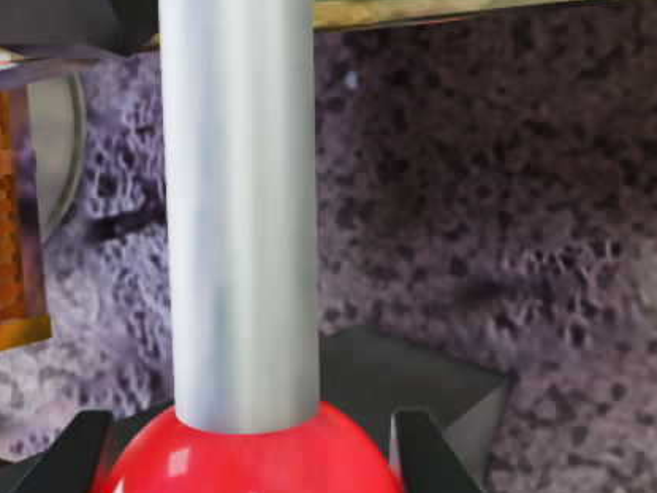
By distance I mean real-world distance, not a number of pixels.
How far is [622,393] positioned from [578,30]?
0.955 feet

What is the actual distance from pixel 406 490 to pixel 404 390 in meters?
0.723

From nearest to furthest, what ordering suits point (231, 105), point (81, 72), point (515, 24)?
point (231, 105)
point (515, 24)
point (81, 72)

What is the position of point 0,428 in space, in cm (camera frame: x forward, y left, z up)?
(116.0, 33.2, -18.4)

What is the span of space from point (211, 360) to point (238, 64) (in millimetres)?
30

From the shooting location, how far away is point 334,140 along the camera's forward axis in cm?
100.0

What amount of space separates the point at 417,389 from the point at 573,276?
0.174 metres

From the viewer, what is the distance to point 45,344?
1132mm

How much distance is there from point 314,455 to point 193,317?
0.019m

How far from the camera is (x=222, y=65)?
0.363ft

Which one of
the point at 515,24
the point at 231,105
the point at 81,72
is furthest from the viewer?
the point at 81,72

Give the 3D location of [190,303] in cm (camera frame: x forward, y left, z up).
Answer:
(11.7, 1.4, -0.6)

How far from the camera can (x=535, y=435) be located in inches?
37.61

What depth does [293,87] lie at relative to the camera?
0.114 m

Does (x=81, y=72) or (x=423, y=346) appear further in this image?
(x=81, y=72)

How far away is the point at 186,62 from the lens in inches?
4.41

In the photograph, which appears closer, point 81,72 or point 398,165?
point 398,165

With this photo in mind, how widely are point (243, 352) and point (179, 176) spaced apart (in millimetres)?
19

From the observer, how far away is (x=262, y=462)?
0.380 feet

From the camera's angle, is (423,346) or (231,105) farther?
(423,346)

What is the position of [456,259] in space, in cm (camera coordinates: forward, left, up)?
(96.8, -10.8, -1.1)

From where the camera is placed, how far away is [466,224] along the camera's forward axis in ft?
3.157

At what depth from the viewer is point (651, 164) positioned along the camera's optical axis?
2.963 ft
